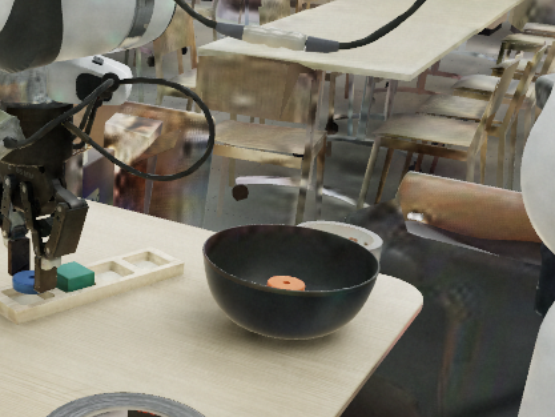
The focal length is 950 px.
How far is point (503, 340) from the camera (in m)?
1.19
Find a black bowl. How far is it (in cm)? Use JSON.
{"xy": [262, 252], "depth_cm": 98.8}
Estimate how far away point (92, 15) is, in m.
0.67
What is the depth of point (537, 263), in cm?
131.5
